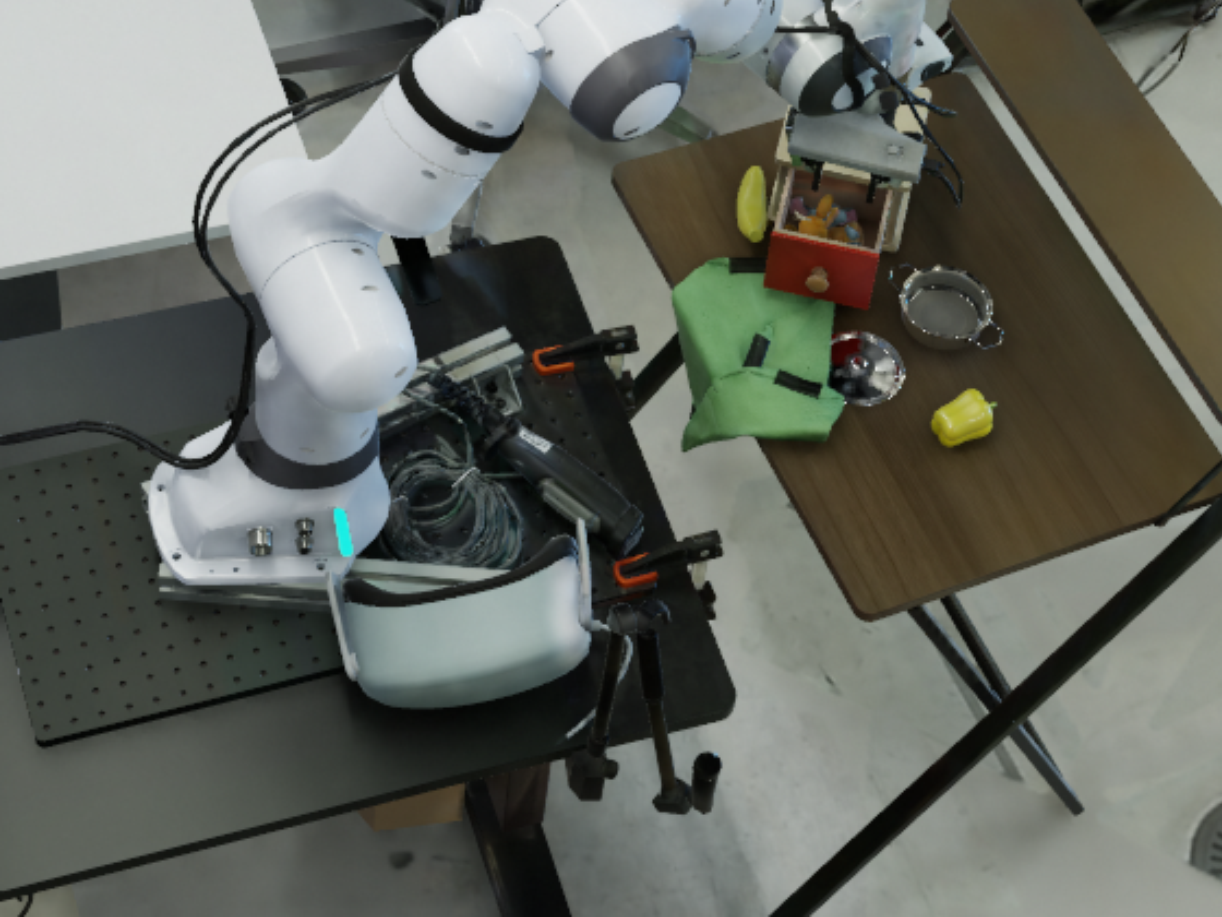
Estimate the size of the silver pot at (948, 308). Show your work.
Actual size ≈ 9.9 cm
Edges: (901, 306), (992, 306)
Size in the image = 992 - 901 = 91 px
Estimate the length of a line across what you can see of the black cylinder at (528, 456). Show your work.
Actual size ≈ 26.6 cm
Edges: (428, 378), (637, 541)
Size in the image = sqrt((637 - 428)^2 + (541 - 378)^2) = 265 px
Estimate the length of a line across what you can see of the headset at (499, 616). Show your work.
Actual size ≈ 23.2 cm
Edges: (340, 649), (590, 598)
Size in the image = sqrt((590 - 340)^2 + (649 - 598)^2) = 255 px
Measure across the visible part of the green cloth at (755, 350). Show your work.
Actual size ≈ 16.1 cm
Edges: (683, 355), (831, 346)
Size in the image = sqrt((831 - 683)^2 + (355 - 346)^2) = 148 px
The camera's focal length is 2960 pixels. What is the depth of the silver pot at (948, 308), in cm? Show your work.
Distance = focal length * actual size / size in the image = 2960 * 9.9 / 91 = 322.0 cm
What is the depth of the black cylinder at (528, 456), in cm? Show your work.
Distance = focal length * actual size / size in the image = 2960 * 26.6 / 265 = 297.1 cm
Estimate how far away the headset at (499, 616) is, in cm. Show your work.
Distance = focal length * actual size / size in the image = 2960 * 23.2 / 255 = 269.3 cm
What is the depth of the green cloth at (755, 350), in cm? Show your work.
Distance = focal length * actual size / size in the image = 2960 * 16.1 / 148 = 322.0 cm
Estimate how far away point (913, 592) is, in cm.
295.4
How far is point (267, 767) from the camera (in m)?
2.707
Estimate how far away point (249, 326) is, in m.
2.587
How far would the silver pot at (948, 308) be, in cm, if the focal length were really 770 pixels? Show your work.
Distance = focal length * actual size / size in the image = 770 * 9.9 / 91 = 83.8 cm
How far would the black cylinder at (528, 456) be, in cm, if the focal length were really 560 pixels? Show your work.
Distance = focal length * actual size / size in the image = 560 * 26.6 / 265 = 56.2 cm
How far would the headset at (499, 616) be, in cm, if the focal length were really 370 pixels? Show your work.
Distance = focal length * actual size / size in the image = 370 * 23.2 / 255 = 33.7 cm
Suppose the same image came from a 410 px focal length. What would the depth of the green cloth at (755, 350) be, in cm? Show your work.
Distance = focal length * actual size / size in the image = 410 * 16.1 / 148 = 44.6 cm
